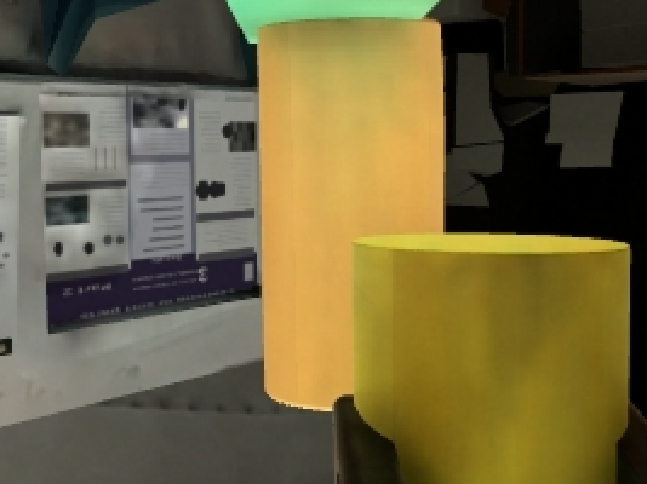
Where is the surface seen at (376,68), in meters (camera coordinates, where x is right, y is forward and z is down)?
(0.010, 0.211, -0.033)

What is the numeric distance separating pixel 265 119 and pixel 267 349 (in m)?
0.048

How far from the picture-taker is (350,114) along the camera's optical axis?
21.1cm

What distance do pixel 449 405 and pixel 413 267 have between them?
0.058ft

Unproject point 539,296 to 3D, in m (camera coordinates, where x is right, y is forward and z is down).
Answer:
(0.026, 0.137, 0.007)

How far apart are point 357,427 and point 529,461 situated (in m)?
0.023

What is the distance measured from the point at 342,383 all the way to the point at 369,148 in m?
0.046

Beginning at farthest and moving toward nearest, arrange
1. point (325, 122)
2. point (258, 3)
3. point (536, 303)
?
1. point (325, 122)
2. point (258, 3)
3. point (536, 303)

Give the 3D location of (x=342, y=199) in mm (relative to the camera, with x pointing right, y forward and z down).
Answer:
(4, 212, -8)

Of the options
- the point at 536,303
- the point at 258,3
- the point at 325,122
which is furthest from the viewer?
the point at 325,122

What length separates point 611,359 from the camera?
143 mm

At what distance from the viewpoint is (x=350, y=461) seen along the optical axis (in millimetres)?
140

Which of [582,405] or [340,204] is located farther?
[340,204]

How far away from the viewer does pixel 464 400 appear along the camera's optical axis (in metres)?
0.139

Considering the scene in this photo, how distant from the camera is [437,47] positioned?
0.724 feet

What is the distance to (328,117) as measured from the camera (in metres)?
0.211

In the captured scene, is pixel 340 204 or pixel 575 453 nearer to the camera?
pixel 575 453

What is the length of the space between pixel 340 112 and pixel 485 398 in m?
0.087

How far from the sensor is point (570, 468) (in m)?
0.140

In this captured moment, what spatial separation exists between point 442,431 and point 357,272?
0.025 metres

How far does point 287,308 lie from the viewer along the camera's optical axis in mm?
220

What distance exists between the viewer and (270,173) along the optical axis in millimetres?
221
